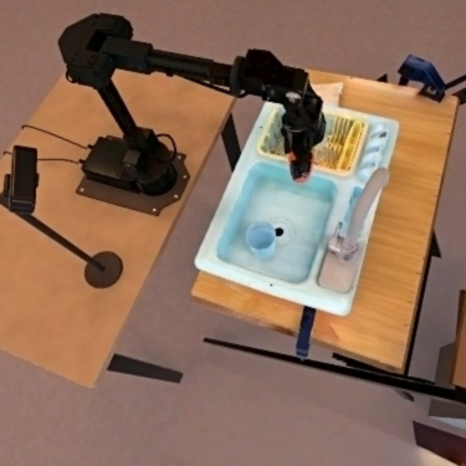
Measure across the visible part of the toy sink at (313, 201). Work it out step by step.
Physical size ≈ 26.2 cm
Endpoints: (231, 177), (372, 219)
Apparent size = √((372 − 231)² + (219 − 177)²) = 147 px
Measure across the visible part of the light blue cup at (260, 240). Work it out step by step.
Physical size ≈ 6.5 cm
Endpoints: (260, 221), (260, 258)
Apparent size = 258 − 221 = 37 px
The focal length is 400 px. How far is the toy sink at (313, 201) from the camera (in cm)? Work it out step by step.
Depth = focal length × physical size ÷ apparent size = 400 × 26.2 ÷ 147 = 71.3 cm
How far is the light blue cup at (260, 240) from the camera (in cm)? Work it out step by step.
Depth = focal length × physical size ÷ apparent size = 400 × 6.5 ÷ 37 = 70.3 cm
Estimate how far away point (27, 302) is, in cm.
77.9
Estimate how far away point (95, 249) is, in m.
0.815
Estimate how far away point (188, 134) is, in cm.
91.8
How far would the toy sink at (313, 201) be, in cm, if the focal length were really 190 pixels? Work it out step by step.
Depth = focal length × physical size ÷ apparent size = 190 × 26.2 ÷ 147 = 33.9 cm
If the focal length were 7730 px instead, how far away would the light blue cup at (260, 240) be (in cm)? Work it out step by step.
Depth = focal length × physical size ÷ apparent size = 7730 × 6.5 ÷ 37 = 1358.0 cm
